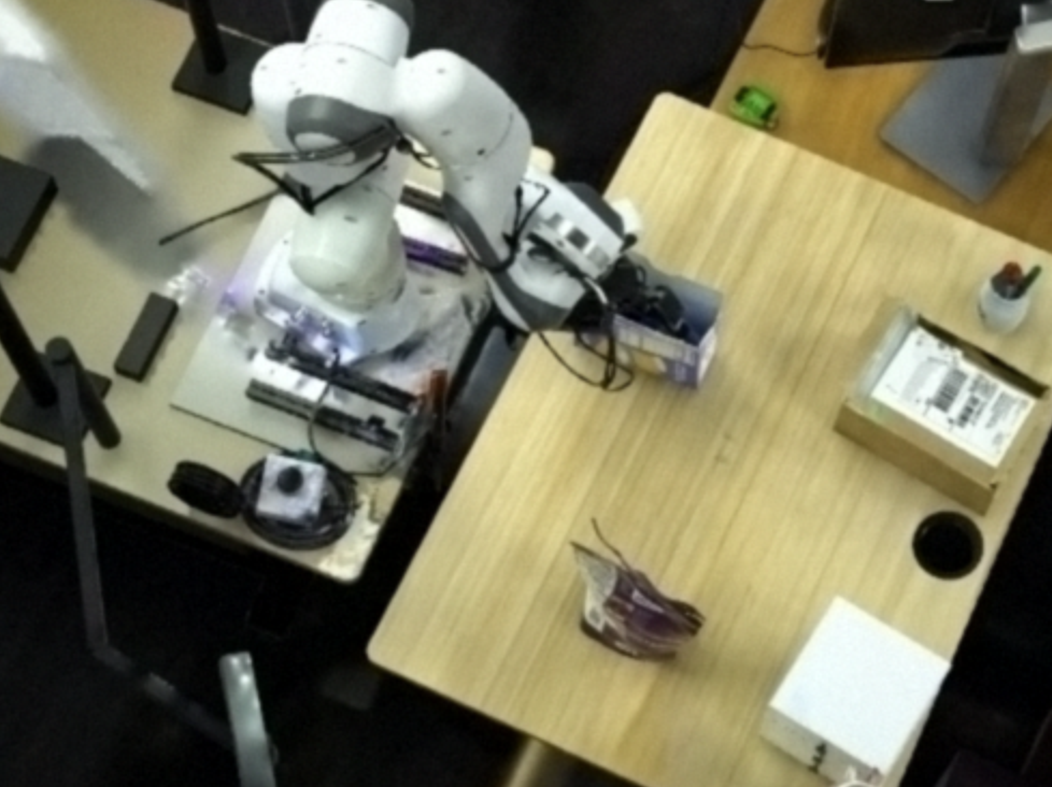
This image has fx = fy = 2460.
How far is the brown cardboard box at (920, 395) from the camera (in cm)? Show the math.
Real size ≈ 25.4 cm
Opposite edges: (850, 354), (1021, 454)
Size in pixels = √((1021 − 850)² + (454 − 354)²) = 198 px
Depth = focal length × real size / size in pixels = 2460 × 25.4 / 198 = 315.6 cm
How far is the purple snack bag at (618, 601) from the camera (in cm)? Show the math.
Real size ≈ 17.4 cm
Opposite edges: (578, 566), (677, 653)
Size in pixels = √((677 − 578)² + (653 − 566)²) = 132 px
Depth = focal length × real size / size in pixels = 2460 × 17.4 / 132 = 324.3 cm
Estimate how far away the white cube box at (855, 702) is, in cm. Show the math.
Real size ≈ 16.4 cm
Opposite edges: (792, 664), (909, 735)
Size in pixels = √((909 − 792)² + (735 − 664)²) = 137 px
Depth = focal length × real size / size in pixels = 2460 × 16.4 / 137 = 294.5 cm
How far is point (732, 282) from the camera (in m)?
3.35
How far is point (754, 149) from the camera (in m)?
3.43
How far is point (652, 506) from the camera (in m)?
3.22
